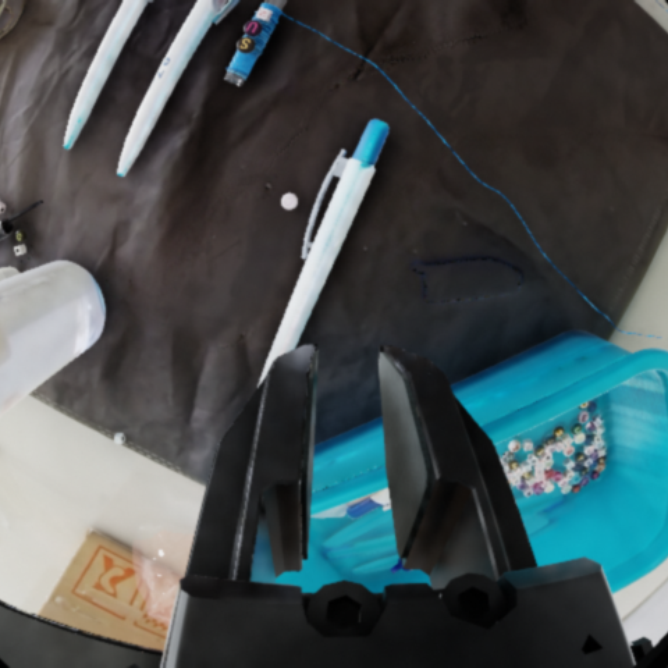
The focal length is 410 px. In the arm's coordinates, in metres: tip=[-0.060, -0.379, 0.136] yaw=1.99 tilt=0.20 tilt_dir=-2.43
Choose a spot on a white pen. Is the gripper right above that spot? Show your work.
White pen: at (333, 223)
Spot straight below the gripper: (348, 283)
Error right in the image ~ -0.007 m
Error up in the image ~ 0.027 m
Image right, in the arm's axes = (cos(yaw), sin(yaw)) = (cos(1.99), sin(1.99)) = (-0.407, 0.913)
Image up, in the arm's axes = (-sin(yaw), cos(yaw)) = (-0.913, -0.407)
Move = error right * image right + error up * image up = -0.007 * (-0.407, 0.913) + 0.027 * (-0.913, -0.407) = (-0.022, -0.017) m
New position = tip + move = (-0.060, -0.379) + (-0.022, -0.017) = (-0.082, -0.396) m
Length of the move = sqrt((-0.022)**2 + (-0.017)**2) = 0.028 m
Lined up (within 0.02 m)? 0.028 >= 0.02, so no
